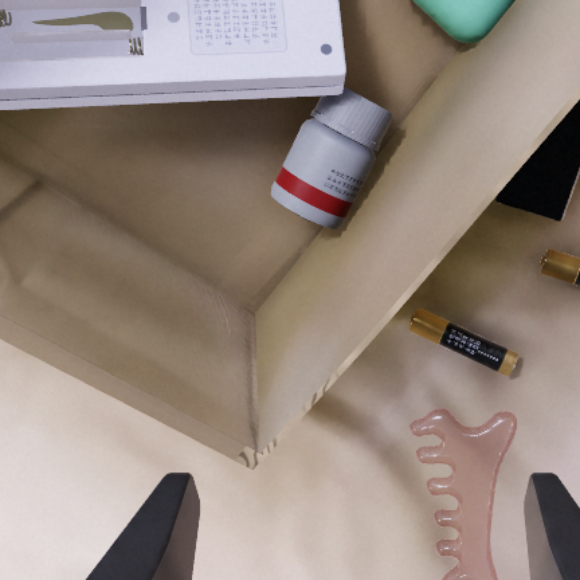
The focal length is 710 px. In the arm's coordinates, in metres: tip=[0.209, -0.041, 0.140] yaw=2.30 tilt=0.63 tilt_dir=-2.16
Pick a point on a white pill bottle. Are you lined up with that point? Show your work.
White pill bottle: at (314, 187)
Where the gripper would land if lowered vertically: (450, 332)
Error right in the image ≈ -0.046 m
Error up in the image ≈ 0.056 m
Image right, in the arm's axes = (cos(yaw), sin(yaw)) = (cos(2.30), sin(2.30)) = (-0.666, 0.746)
Image up, in the arm's axes = (-sin(yaw), cos(yaw)) = (-0.746, -0.666)
Move = error right × image right + error up × image up = -0.046 × (-0.666, 0.746) + 0.056 × (-0.746, -0.666) = (-0.011, -0.072) m
Goal = tip + move = (0.209, -0.041) + (-0.011, -0.072) = (0.198, -0.113) m
Distance to move = √((-0.011)² + (-0.072)²) = 0.073 m
Lined up (within 0.02 m)? 0.073 ≥ 0.02, so no
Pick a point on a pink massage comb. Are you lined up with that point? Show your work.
Pink massage comb: at (470, 467)
Where the gripper would land if lowered vertically: (450, 332)
Error right in the image ≈ 0.008 m
Error up in the image ≈ -0.054 m
Image right, in the arm's axes = (cos(yaw), sin(yaw)) = (cos(2.30), sin(2.30)) = (-0.666, 0.746)
Image up, in the arm's axes = (-sin(yaw), cos(yaw)) = (-0.746, -0.666)
Move = error right × image right + error up × image up = 0.008 × (-0.666, 0.746) + (-0.054) × (-0.746, -0.666) = (0.035, 0.042) m
Goal = tip + move = (0.209, -0.041) + (0.035, 0.042) = (0.244, 0.001) m
Distance to move = √(0.035² + 0.042²) = 0.055 m
Lined up (within 0.02 m)? 0.055 ≥ 0.02, so no
